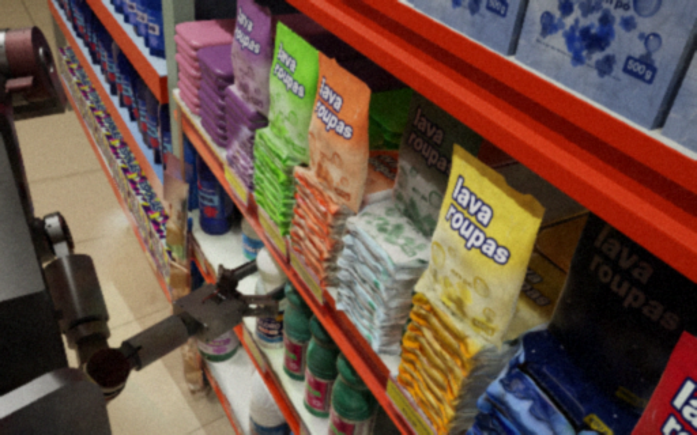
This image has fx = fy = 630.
Camera-to-yellow-orange bag seen at (439, 351) range?
Answer: 26.3 in
Could you figure out which of point (117, 177) and point (576, 233) is farther away?
Answer: point (117, 177)
Estimate the true distance between point (384, 192) and point (89, 11).
Answer: 68.2 in
Looking from the camera, how much further away is point (89, 11) than point (384, 192)?
Answer: 51.1 in
